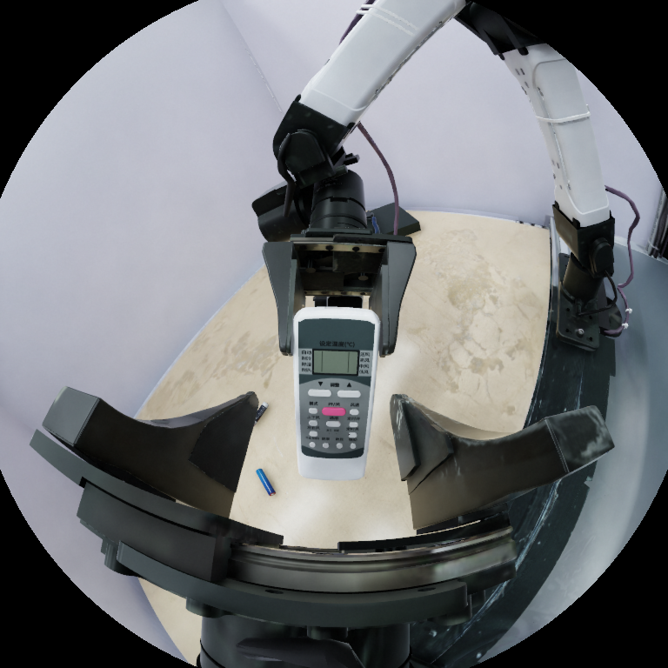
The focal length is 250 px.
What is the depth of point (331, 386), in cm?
15.3
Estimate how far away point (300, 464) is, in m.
0.169
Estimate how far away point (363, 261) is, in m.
0.200
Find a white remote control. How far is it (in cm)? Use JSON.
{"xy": [350, 364], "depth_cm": 15.1}
